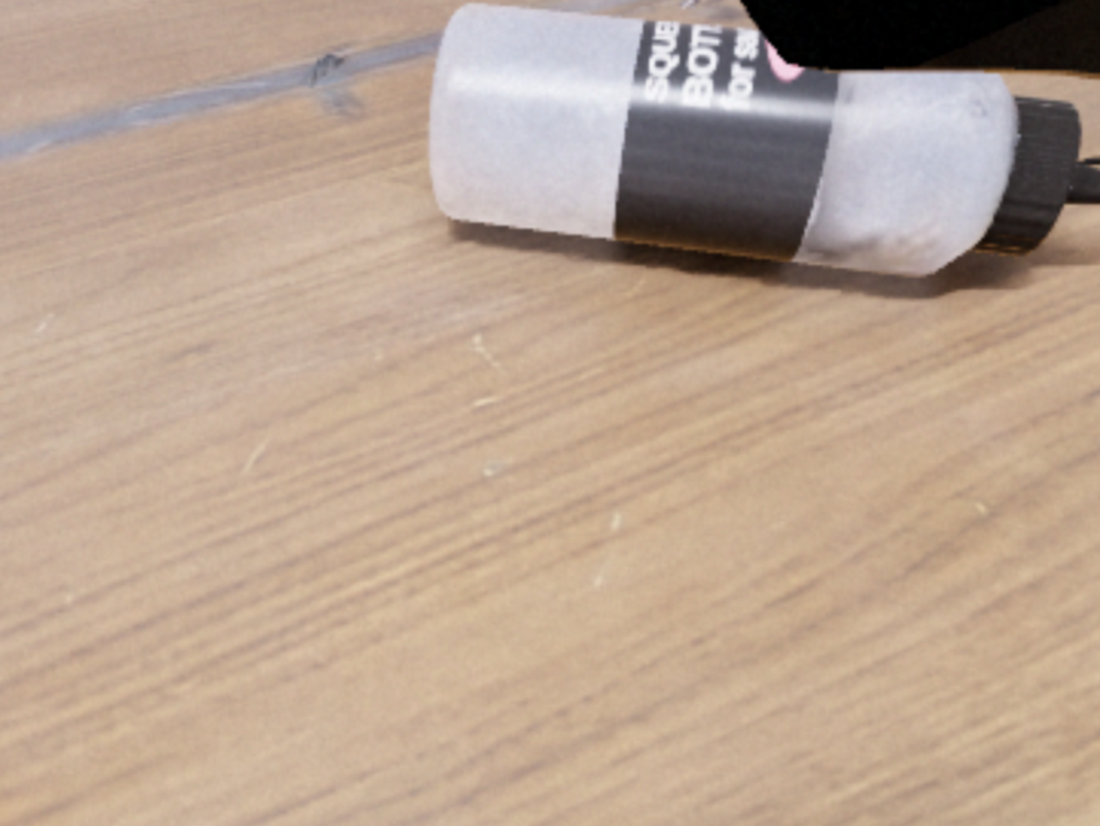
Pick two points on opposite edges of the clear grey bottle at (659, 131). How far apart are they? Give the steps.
Actual size ≈ 15.8 cm
Edge pixels: (429, 103), (1008, 175)
Size in the image = √((1008 − 429)² + (175 − 103)²) = 583 px
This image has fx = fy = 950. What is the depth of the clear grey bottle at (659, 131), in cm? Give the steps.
Depth = focal length × actual size ÷ size in the image = 950 × 15.8 ÷ 583 = 25.7 cm
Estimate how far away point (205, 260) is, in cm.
30.3
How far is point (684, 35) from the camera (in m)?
0.264
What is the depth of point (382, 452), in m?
0.254
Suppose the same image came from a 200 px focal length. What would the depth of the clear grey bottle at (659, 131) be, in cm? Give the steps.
Depth = focal length × actual size ÷ size in the image = 200 × 15.8 ÷ 583 = 5.4 cm
